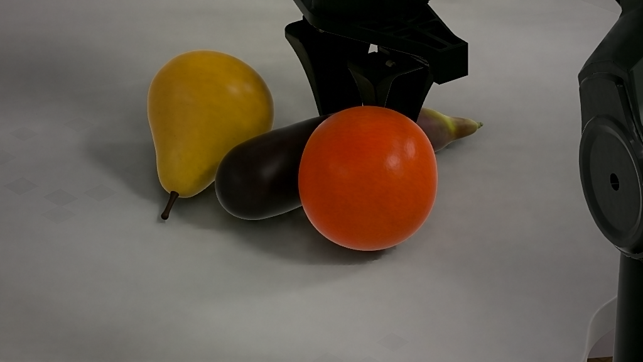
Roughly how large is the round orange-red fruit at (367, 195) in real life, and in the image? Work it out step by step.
Actual span: about 7.8 cm
Edges: (367, 105), (367, 250)
Span in pixels = 250 - 105 = 145 px
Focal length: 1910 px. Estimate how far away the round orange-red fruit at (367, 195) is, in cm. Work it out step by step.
Distance from the camera = focal length * actual span / span in pixels = 1910 * 7.8 / 145 = 102.7 cm
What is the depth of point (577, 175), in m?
1.11
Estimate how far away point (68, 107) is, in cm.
118.3
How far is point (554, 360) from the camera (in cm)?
95.6
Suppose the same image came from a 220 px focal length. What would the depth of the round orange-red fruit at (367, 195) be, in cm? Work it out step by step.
Distance from the camera = focal length * actual span / span in pixels = 220 * 7.8 / 145 = 11.8 cm
